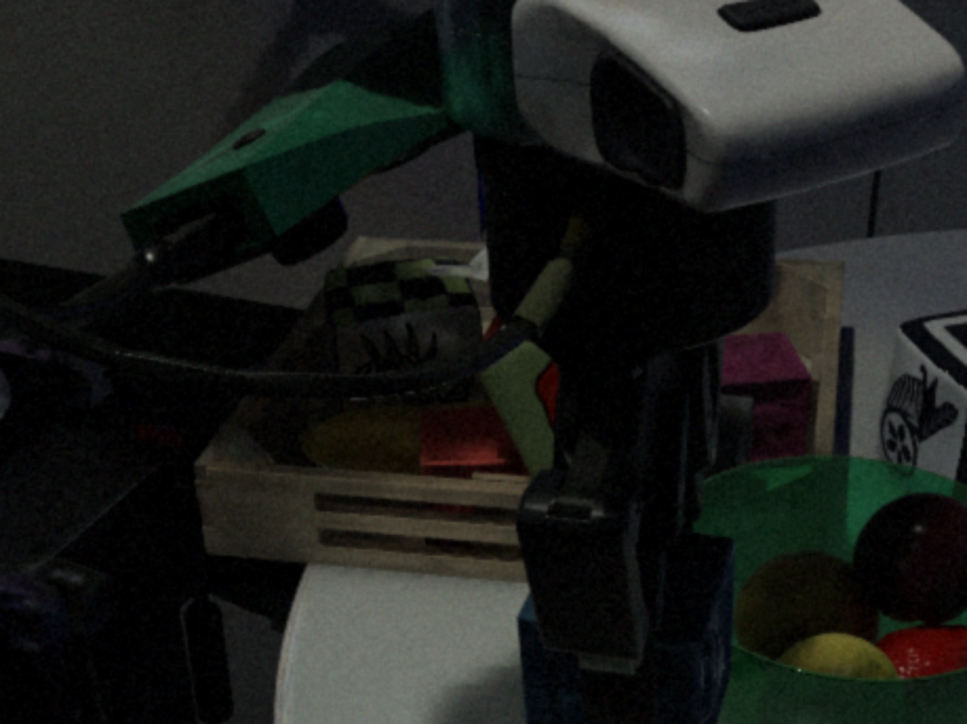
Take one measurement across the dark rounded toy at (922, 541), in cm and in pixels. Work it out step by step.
Physical span ~ 5.2 cm
Opposite edges: (922, 492), (922, 620)
Apparent span = 620 - 492 = 128 px
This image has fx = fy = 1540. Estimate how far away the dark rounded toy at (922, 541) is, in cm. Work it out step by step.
Distance from the camera = focal length * physical span / apparent span = 1540 * 5.2 / 128 = 62.6 cm
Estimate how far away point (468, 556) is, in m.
0.736
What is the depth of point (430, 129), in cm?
37.5
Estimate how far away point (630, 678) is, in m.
0.444
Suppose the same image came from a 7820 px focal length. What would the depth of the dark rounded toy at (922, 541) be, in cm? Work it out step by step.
Distance from the camera = focal length * physical span / apparent span = 7820 * 5.2 / 128 = 317.7 cm
